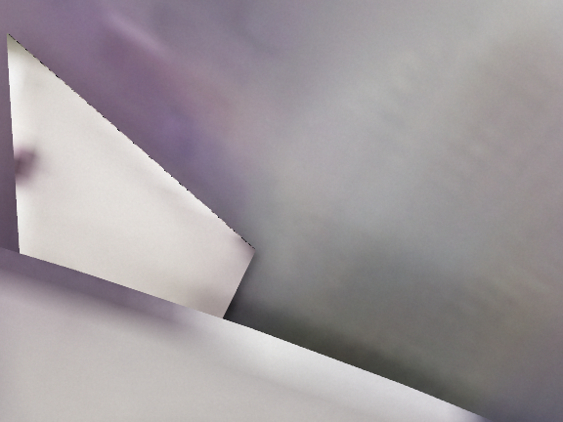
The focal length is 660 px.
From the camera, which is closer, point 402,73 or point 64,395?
point 64,395

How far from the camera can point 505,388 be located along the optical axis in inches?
6.25

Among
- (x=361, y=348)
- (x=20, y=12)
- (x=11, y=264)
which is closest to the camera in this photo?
(x=11, y=264)

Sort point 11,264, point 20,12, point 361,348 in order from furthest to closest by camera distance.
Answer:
point 361,348, point 20,12, point 11,264

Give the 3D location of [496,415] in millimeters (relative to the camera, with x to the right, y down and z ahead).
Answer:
(53, 50, 162)

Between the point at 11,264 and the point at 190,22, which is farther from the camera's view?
the point at 190,22

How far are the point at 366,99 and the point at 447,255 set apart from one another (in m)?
0.040

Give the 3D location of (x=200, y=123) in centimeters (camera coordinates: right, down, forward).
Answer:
(-1.6, -1.8, 13.2)

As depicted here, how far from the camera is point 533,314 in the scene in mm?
151

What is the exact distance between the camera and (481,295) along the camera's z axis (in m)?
0.149

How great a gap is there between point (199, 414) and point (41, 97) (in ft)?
0.273

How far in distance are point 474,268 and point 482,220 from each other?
12 millimetres

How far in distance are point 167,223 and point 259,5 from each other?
4.8cm

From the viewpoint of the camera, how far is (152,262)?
0.465 ft

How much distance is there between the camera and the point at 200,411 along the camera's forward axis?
0.220ft

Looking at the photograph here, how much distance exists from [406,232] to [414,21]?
0.044 metres

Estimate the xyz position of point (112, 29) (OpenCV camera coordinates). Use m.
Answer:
(-0.032, -0.034, 0.125)

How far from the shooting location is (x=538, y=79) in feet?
0.428

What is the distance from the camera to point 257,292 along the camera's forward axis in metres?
0.147

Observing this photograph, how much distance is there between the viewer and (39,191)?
0.135m

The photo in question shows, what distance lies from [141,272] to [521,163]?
8.4 cm

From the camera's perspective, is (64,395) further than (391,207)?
No

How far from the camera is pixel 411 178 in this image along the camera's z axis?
138 millimetres
